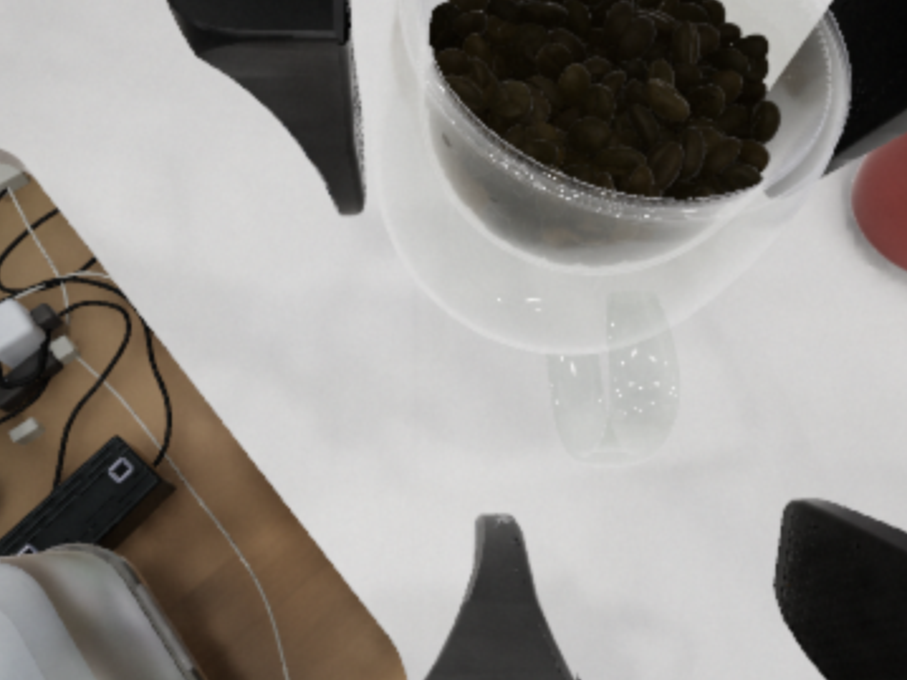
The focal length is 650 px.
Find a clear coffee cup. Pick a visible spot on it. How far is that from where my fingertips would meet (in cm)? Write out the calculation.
Where the fingertips would meet: at (643, 547), depth ≈ 11.6 cm
Clear coffee cup: at (625, 299), depth ≈ 12.1 cm
Forward = object depth - fingertip depth = 12.1 - 11.6 = 0.5 cm
Right of the fingertips ≈ -0.2 cm
Down from the fingertips ≈ -4.5 cm
Straight-line distance = √(forward² + right² + down²) = √(0.5² + (-0.2)² + (-4.5)²) = 4.5 cm
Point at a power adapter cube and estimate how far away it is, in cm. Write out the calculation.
Position in the image: (16, 329)
Edge pixels: (1, 303), (37, 353)
Size in the image = √((37 - 1)² + (353 - 303)²) = 62 px
Actual size ≈ 9.2 cm
Depth = focal length · actual size / size in the image = 650 · 9.2 / 62 = 96.5 cm
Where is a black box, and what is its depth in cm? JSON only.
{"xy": [92, 511], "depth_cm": 90.6}
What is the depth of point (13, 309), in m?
1.00
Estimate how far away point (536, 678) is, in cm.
6.1
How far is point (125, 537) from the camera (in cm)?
95.3
